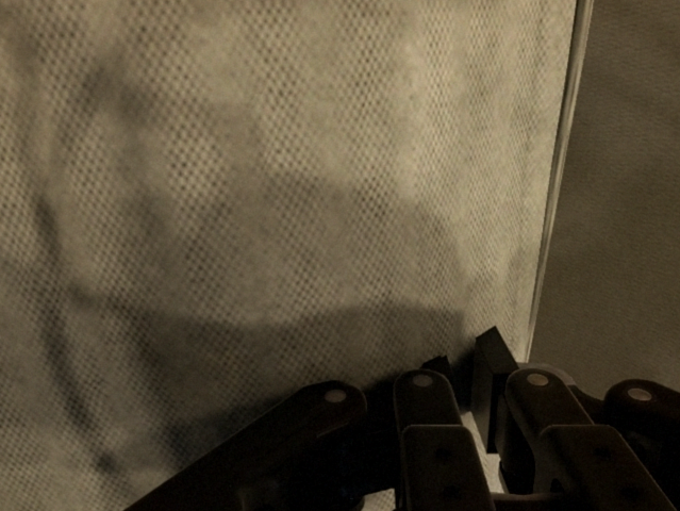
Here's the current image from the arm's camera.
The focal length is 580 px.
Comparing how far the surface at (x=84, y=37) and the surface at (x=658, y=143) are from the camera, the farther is the surface at (x=658, y=143).
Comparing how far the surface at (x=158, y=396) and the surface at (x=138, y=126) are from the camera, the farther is the surface at (x=158, y=396).
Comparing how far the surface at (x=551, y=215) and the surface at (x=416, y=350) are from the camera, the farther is the surface at (x=551, y=215).
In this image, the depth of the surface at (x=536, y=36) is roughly 13.3 cm.
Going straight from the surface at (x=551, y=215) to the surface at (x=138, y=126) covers 11.2 cm.
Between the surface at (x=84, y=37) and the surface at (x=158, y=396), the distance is 6.9 cm.
